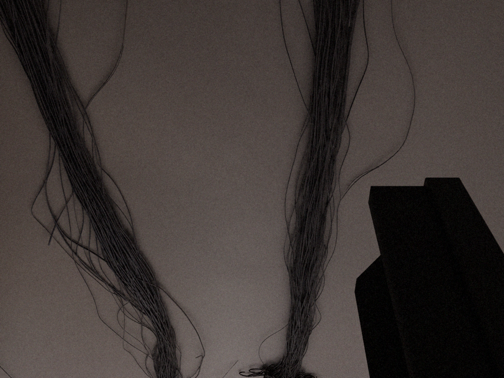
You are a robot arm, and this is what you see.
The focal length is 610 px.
The lateral move that lines the hand up with the point at x=11, y=308 is 5 inches to the left.
The point at x=11, y=308 sits 15 inches from the camera.
The point at x=210, y=73 lies roughly 6 inches from the fingertips.
Distance from the fingertips to the point at x=282, y=249: 10 inches.
